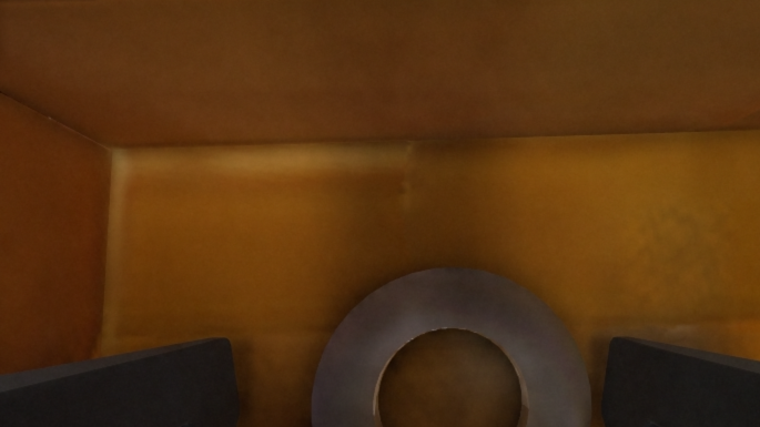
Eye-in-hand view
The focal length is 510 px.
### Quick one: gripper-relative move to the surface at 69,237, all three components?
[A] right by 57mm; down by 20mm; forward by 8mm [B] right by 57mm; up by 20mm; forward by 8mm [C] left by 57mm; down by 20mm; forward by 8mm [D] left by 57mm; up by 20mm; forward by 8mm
[D]

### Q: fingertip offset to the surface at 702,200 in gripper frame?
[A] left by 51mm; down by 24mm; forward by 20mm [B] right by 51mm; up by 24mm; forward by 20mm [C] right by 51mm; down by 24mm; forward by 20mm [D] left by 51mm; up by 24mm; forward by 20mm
[B]

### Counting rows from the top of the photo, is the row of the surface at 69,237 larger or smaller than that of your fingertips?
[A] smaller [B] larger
[A]

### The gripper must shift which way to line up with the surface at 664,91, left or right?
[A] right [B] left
[A]

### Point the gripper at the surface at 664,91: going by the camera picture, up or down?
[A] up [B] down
[A]

